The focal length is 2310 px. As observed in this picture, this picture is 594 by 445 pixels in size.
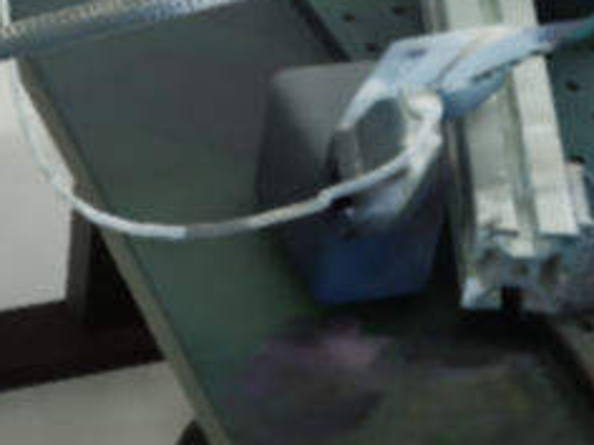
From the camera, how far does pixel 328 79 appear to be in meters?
0.92

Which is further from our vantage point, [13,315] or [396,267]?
[13,315]

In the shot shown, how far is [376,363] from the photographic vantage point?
885mm

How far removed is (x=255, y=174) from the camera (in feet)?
3.11

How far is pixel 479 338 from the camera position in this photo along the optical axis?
2.967 ft

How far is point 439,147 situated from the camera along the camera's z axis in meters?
0.85

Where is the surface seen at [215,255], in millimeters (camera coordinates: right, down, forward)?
(-33, 13, 926)

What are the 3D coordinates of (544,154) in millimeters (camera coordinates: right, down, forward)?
(98, -27, 918)

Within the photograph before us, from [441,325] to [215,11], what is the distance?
23.1cm

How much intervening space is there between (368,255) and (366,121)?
6.3 centimetres

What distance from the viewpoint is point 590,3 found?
42.93 inches

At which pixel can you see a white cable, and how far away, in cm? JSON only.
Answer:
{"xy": [237, 225], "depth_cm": 83.7}

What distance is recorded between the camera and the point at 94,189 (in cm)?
95.7

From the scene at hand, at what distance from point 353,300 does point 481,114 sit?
9.6cm

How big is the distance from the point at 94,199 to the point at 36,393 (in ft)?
3.23

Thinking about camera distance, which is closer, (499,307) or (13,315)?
(499,307)

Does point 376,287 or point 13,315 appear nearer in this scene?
point 376,287

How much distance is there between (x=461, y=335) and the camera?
0.90 meters
